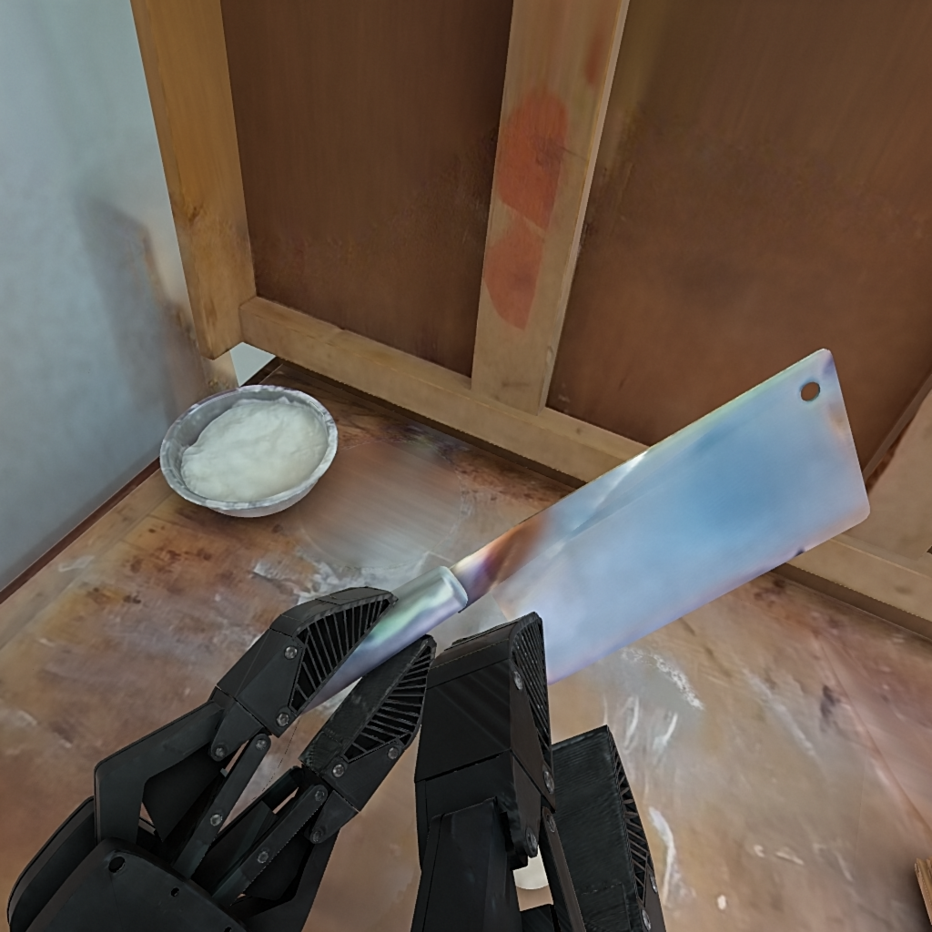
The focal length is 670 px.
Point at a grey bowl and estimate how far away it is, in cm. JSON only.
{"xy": [200, 419], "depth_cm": 62.0}
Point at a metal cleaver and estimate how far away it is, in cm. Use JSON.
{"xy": [727, 503], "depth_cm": 29.9}
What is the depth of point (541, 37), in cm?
40.0
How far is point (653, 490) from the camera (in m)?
0.29
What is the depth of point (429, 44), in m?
0.45
